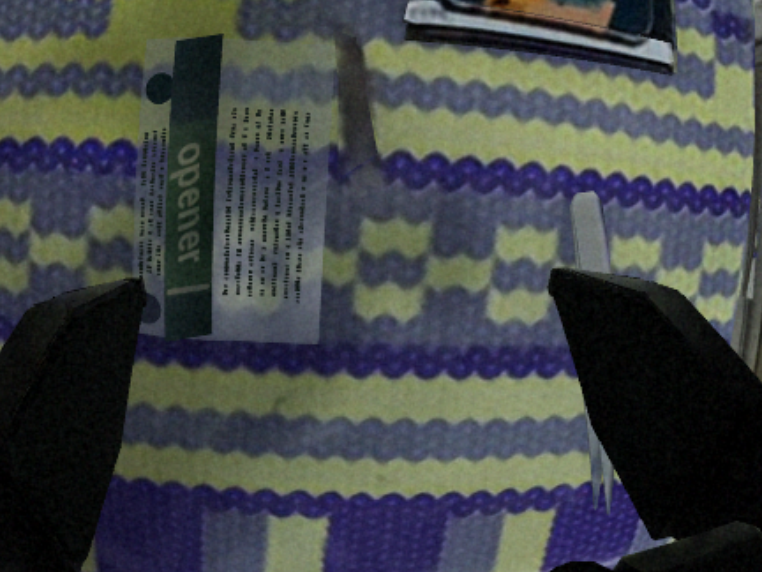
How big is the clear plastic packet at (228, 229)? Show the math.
Real span ≈ 8.6 cm
Opposite edges: (222, 340), (239, 39)
Span in pixels = √((239 − 222)² + (340 − 39)²) = 301 px
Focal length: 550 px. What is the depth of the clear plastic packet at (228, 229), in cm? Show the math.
Depth = focal length × real span ÷ span in pixels = 550 × 8.6 ÷ 301 = 15.7 cm
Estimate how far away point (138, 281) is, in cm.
9.8
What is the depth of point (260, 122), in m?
0.151
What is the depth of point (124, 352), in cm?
8.7
